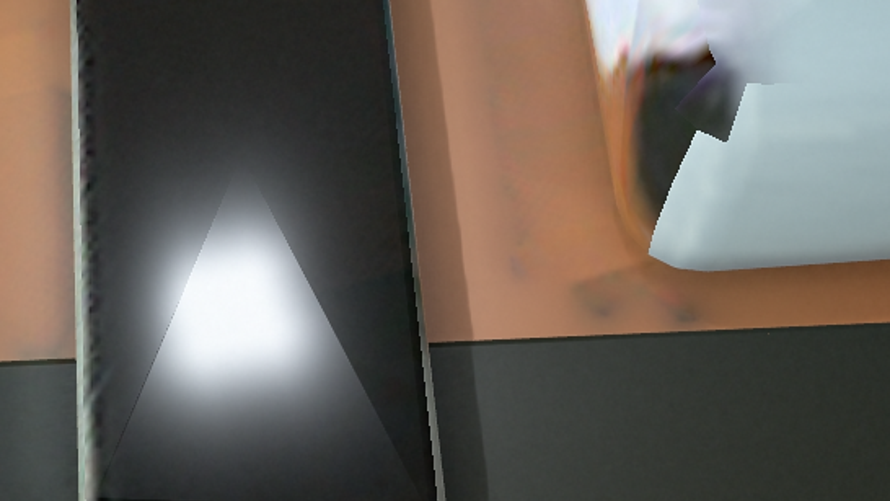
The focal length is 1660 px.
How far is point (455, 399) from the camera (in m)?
0.334
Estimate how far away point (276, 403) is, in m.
0.320
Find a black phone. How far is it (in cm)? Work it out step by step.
Location: (286, 354)
Edges: (75, 255), (417, 249)
Size in the image = √((417 − 75)² + (255 − 249)²) = 342 px
Actual size ≈ 6.9 cm
Distance from the camera = focal length × actual size / size in the image = 1660 × 6.9 / 342 = 33.5 cm
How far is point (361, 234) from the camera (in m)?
0.341
